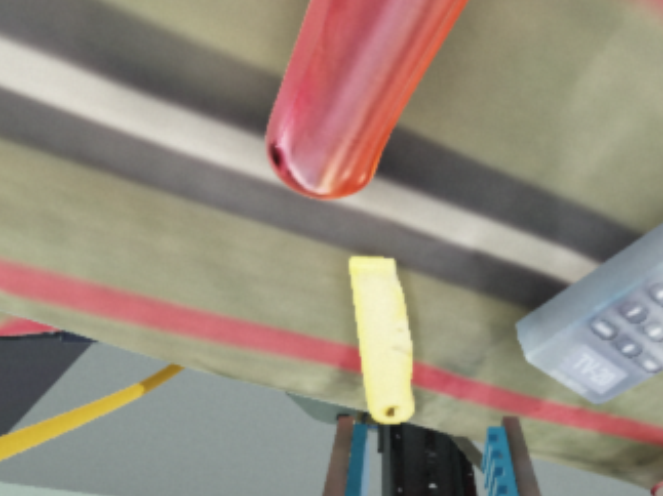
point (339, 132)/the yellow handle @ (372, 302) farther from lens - The yellow handle @ (372, 302)
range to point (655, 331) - 10.9cm
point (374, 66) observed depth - 7.2cm
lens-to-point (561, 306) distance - 11.9cm
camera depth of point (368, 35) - 6.9cm
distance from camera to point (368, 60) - 7.1cm
